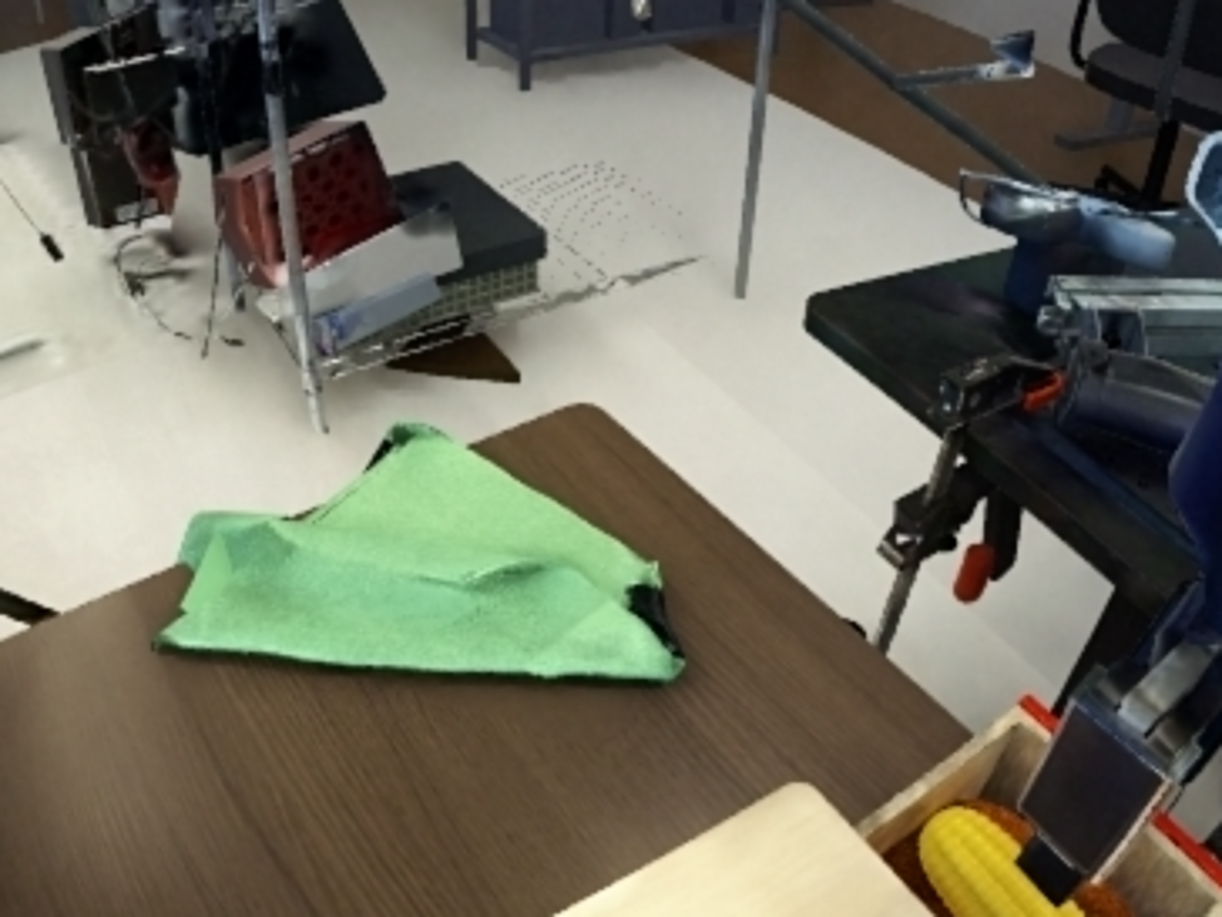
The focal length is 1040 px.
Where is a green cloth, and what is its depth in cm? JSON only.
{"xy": [384, 586], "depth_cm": 50.5}
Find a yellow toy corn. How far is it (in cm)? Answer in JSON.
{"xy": [965, 844], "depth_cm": 32.4}
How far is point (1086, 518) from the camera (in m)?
0.526
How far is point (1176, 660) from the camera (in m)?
0.214
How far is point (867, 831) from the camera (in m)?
0.324
